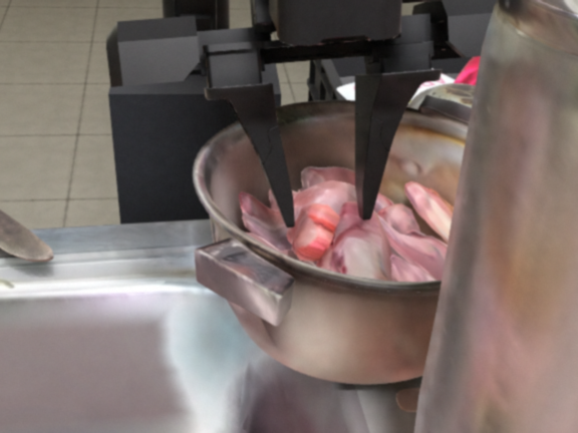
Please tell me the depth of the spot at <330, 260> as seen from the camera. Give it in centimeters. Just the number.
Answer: 39.2
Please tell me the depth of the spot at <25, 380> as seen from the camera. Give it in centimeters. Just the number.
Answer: 46.2
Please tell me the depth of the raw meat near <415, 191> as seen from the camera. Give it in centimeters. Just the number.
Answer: 43.5
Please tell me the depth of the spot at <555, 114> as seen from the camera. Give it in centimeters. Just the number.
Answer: 19.8
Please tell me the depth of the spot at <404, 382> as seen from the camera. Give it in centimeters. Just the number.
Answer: 39.2
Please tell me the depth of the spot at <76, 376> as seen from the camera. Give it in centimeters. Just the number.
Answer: 46.5
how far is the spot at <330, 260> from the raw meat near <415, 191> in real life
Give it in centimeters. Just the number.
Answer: 7.4
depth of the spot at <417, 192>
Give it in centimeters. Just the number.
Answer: 43.5
